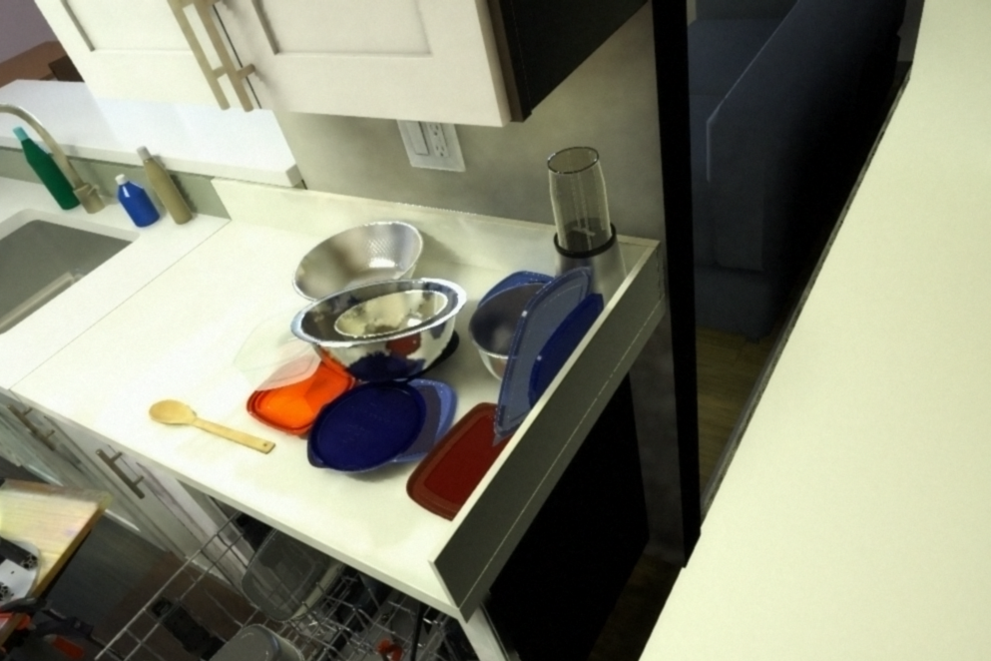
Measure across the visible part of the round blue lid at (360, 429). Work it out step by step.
Actual size ~ 19.0 cm
Opposite edges: (312, 454), (424, 398)
Size in the image = sqrt((424 - 312)**2 + (454 - 398)**2) = 125 px
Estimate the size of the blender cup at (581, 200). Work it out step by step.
Actual size ~ 15.8 cm
Opposite edges: (577, 146), (586, 257)
Size in the image = sqrt((586 - 577)**2 + (257 - 146)**2) = 111 px
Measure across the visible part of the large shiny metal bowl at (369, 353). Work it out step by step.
Actual size ~ 22.5 cm
Opposite edges: (311, 345), (454, 316)
Size in the image = sqrt((454 - 311)**2 + (345 - 316)**2) = 146 px
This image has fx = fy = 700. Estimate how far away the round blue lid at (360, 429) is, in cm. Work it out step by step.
Depth = focal length * actual size / size in the image = 700 * 19.0 / 125 = 106.4 cm
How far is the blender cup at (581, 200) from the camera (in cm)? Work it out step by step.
Depth = focal length * actual size / size in the image = 700 * 15.8 / 111 = 99.6 cm
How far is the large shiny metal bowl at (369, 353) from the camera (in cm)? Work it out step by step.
Depth = focal length * actual size / size in the image = 700 * 22.5 / 146 = 107.9 cm
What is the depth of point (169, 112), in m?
1.92
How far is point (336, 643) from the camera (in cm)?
128.4
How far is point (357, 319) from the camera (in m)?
1.21
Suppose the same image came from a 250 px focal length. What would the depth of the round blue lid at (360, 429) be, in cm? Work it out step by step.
Depth = focal length * actual size / size in the image = 250 * 19.0 / 125 = 38.0 cm
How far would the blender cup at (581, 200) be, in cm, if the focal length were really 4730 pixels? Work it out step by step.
Depth = focal length * actual size / size in the image = 4730 * 15.8 / 111 = 673.3 cm
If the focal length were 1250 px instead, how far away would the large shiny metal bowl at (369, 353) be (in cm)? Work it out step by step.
Depth = focal length * actual size / size in the image = 1250 * 22.5 / 146 = 192.6 cm
